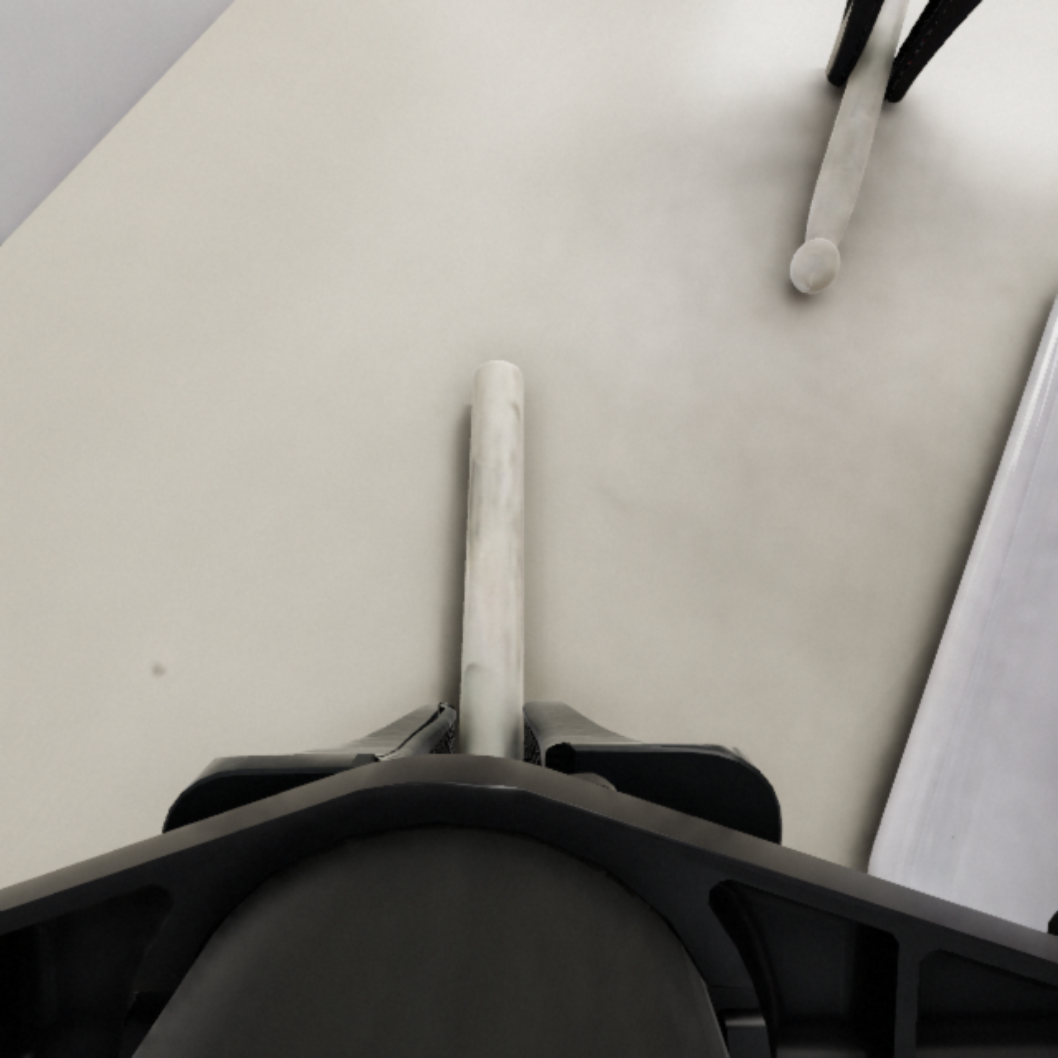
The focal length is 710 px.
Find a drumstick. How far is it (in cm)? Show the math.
Position in the image: (503, 614)
Edge pixels: (466, 559), (523, 560)
Size in pixels = √((523 - 466)² + (560 - 559)²) = 57 px
Actual size ≈ 1.4 cm
Depth = focal length · actual size / size in pixels = 710 · 1.4 / 57 = 17.4 cm
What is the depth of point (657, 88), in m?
0.277
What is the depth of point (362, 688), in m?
0.172
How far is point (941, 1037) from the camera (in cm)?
7.5
